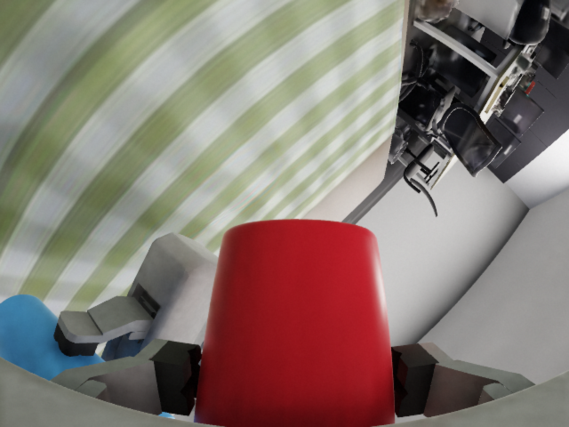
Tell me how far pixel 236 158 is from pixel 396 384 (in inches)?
9.57

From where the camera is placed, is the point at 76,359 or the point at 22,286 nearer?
the point at 76,359

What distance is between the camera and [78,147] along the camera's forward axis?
0.15 m

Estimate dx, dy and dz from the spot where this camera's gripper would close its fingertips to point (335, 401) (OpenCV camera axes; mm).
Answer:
(8, -9, -31)

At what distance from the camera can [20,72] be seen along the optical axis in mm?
88

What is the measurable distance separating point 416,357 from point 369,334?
2.3 cm

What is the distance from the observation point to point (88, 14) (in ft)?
0.31

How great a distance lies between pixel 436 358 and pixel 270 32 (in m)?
0.21

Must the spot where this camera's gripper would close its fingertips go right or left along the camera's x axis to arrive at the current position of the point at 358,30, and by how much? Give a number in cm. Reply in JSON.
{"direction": "right", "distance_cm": 7.0}

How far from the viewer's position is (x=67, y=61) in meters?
0.10

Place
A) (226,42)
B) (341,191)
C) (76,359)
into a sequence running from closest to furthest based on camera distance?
(76,359)
(226,42)
(341,191)

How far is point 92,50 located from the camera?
0.362ft

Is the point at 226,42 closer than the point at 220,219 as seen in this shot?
Yes

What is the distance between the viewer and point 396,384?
0.07m

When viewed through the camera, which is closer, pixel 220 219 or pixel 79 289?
pixel 79 289

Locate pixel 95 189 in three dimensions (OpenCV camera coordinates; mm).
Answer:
(-136, -18, 179)

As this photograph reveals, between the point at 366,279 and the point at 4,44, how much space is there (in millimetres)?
174

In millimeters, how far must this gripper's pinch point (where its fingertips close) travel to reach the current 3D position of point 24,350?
125

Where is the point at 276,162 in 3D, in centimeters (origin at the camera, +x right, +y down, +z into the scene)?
(-1.0, -5.9, 33.4)

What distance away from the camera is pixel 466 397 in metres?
0.05

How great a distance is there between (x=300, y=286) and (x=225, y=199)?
26.7 cm

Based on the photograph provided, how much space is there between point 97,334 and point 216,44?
18.1 centimetres

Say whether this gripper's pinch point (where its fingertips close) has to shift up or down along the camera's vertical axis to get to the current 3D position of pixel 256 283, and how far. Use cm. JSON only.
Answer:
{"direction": "up", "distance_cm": 3.3}

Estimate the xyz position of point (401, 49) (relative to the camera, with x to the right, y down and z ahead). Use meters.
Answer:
(0.156, -0.220, 0.326)

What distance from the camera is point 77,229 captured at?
19.0 cm

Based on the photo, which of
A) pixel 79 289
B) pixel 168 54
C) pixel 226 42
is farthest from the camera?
pixel 79 289

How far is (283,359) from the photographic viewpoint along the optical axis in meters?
0.06
